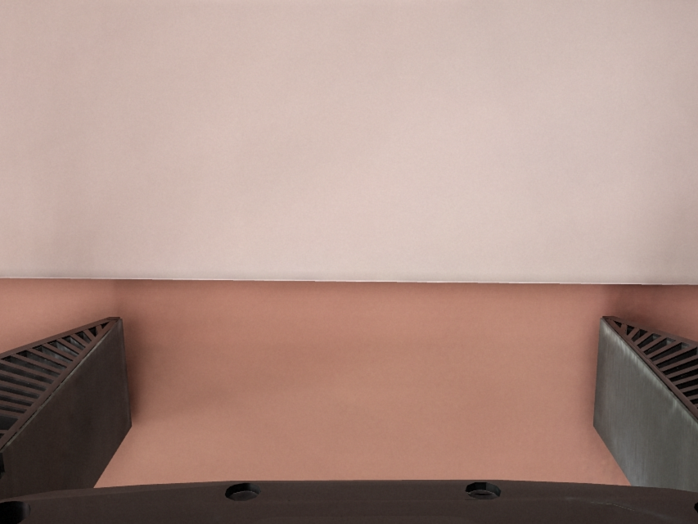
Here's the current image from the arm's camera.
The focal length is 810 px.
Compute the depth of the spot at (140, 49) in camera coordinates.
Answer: Looks like 6 inches.
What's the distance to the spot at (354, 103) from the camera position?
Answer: 6 inches.
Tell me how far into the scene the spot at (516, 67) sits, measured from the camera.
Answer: Around 6 inches.
